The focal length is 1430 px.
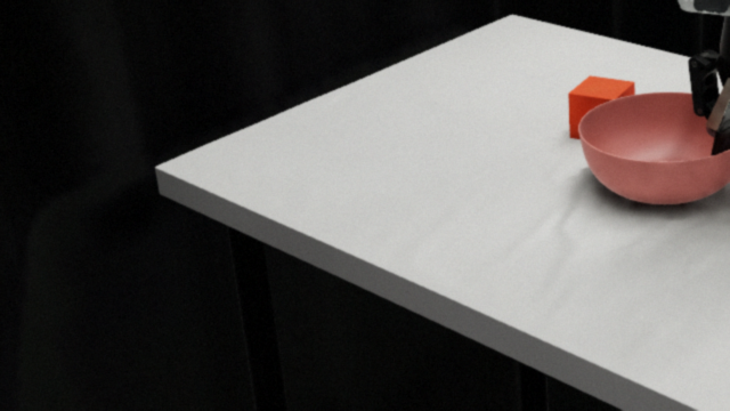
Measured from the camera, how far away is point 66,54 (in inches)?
67.99

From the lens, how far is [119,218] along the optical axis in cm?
183.9

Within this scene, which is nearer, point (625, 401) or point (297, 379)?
point (625, 401)

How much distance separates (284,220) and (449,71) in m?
0.416

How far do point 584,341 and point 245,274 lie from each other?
547 mm

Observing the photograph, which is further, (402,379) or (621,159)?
(402,379)

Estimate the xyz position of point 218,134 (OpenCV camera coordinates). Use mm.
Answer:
(-195, -95, 1910)

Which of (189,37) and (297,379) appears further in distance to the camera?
(297,379)

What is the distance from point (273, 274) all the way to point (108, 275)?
27.6cm

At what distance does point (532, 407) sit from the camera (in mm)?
2105

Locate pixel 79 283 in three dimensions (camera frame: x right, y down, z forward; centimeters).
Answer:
(-36.9, 10.1, 185.1)

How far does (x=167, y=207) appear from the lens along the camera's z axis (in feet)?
6.302

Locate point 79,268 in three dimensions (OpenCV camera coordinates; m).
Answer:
(-0.367, 0.081, 1.843)

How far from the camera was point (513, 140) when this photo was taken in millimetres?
1581

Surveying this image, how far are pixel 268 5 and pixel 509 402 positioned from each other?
36.24 inches

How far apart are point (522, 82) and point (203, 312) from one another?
1.935ft

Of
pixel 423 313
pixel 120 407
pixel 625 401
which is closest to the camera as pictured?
pixel 625 401

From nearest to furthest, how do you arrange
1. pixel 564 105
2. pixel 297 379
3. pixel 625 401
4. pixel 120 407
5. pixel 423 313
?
pixel 625 401
pixel 423 313
pixel 564 105
pixel 120 407
pixel 297 379

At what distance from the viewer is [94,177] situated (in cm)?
180.2

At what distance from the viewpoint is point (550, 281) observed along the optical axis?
1302 millimetres

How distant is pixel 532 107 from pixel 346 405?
30.15 inches

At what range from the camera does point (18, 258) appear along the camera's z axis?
70.22 inches

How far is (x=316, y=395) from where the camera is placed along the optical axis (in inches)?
85.63
